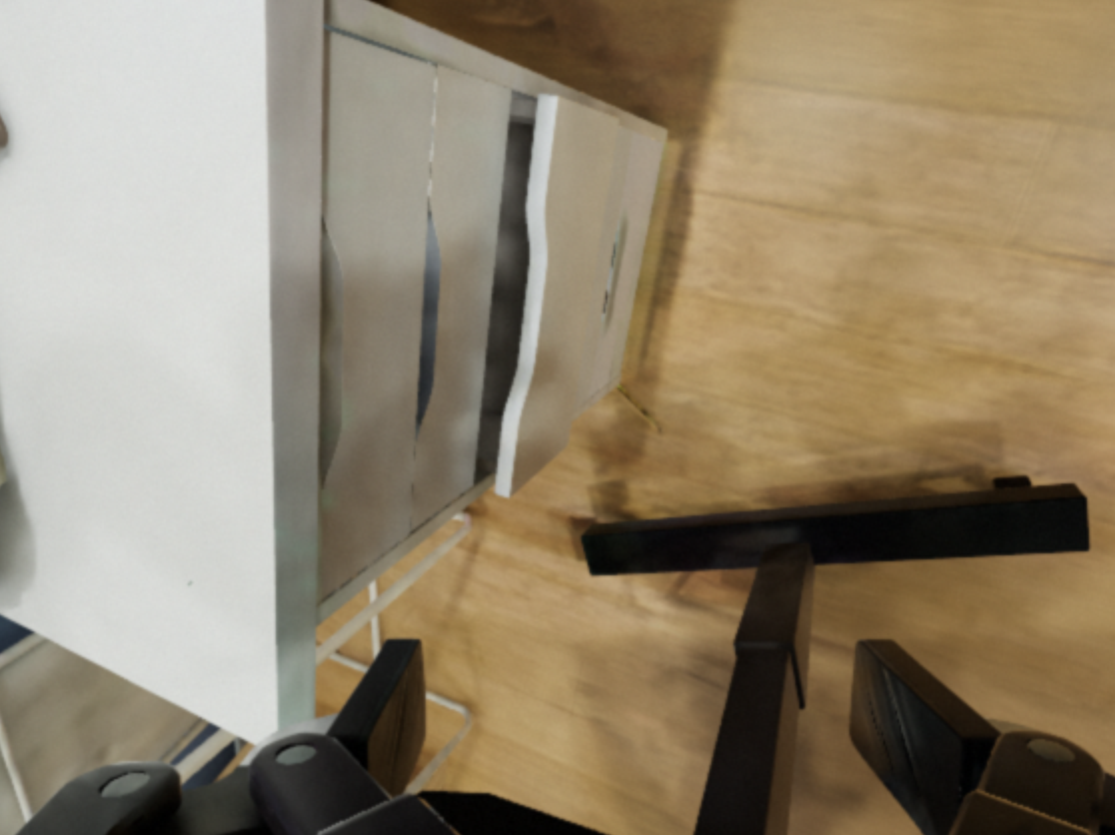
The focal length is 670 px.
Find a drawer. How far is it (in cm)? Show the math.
Pixel: (618, 282)
Edges: (606, 385), (648, 138)
Apparent size = √((648 − 606)² + (385 − 138)²) = 251 px
True size ≈ 32.6 cm
Distance from the camera = focal length × true size / apparent size = 670 × 32.6 / 251 = 87.0 cm
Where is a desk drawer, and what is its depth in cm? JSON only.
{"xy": [468, 130], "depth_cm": 45.0}
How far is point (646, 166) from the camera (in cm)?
85.4
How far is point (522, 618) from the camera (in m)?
1.28
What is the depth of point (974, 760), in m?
0.10
